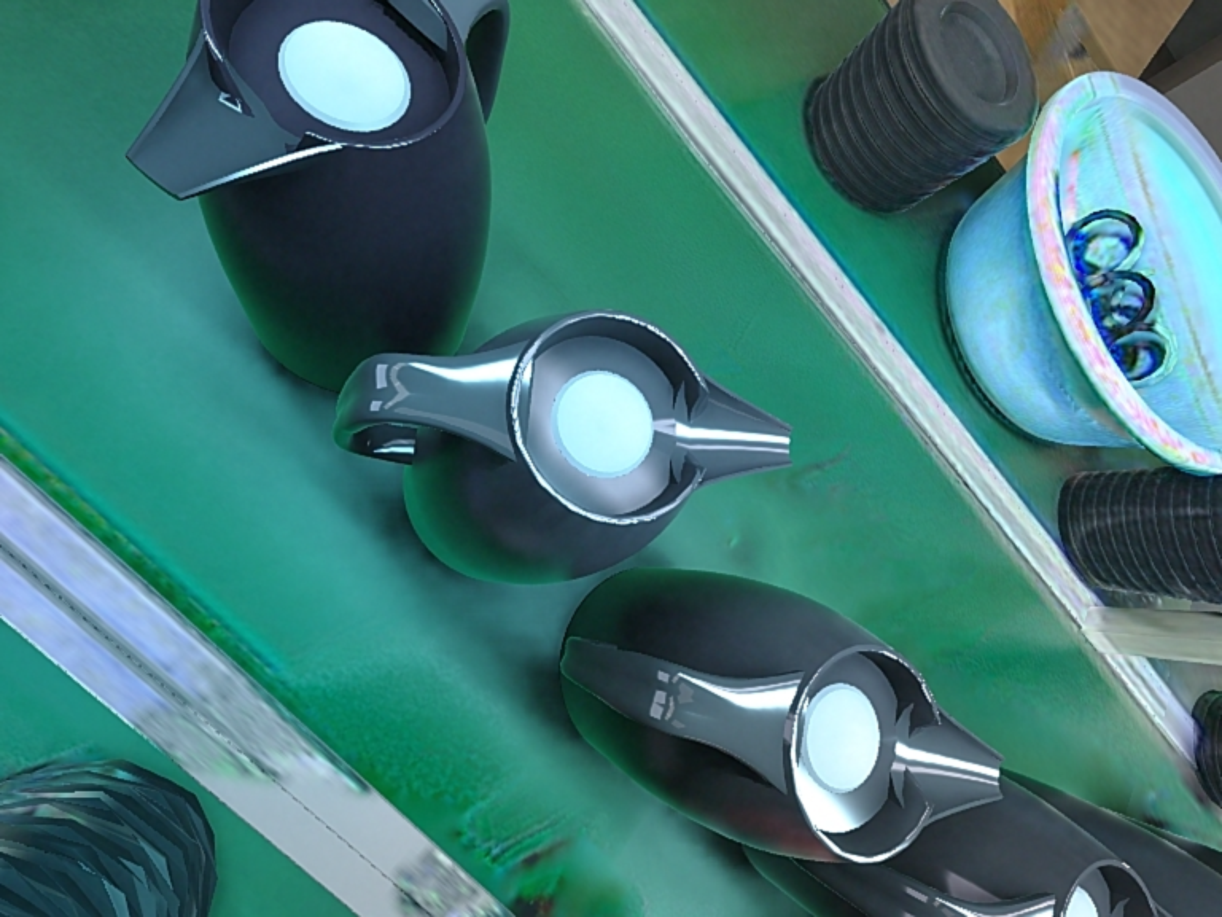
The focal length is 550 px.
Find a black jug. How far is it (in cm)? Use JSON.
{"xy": [770, 771], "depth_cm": 19.4}
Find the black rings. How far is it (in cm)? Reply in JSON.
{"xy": [1135, 226], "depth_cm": 56.6}
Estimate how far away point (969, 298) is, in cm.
53.1
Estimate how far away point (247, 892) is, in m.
0.286
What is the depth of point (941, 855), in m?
0.263
